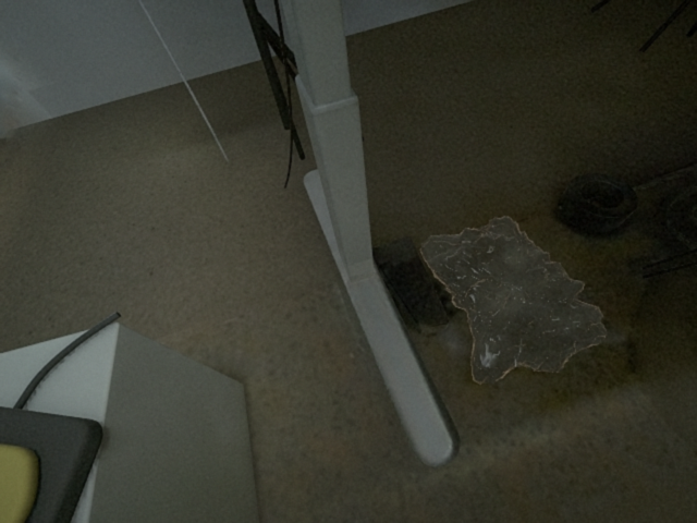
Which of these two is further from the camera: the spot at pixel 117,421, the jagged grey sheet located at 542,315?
the jagged grey sheet located at 542,315
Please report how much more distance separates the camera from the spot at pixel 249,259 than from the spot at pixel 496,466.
about 25.2 cm
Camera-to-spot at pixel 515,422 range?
about 47.2 cm
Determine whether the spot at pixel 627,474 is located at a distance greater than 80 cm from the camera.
no
